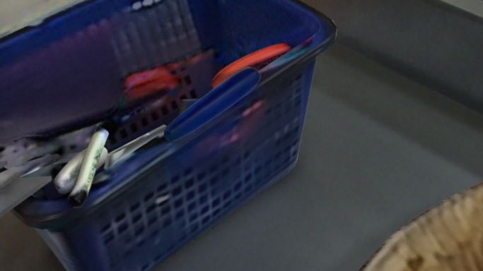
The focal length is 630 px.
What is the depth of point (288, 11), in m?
0.527
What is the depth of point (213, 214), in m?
0.508
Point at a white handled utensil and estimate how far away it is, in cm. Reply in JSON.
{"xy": [71, 178], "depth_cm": 36.4}
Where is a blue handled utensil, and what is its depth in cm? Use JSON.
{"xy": [193, 109], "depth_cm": 40.9}
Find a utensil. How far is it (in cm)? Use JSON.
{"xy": [10, 179], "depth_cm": 34.9}
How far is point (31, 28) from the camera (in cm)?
48.7
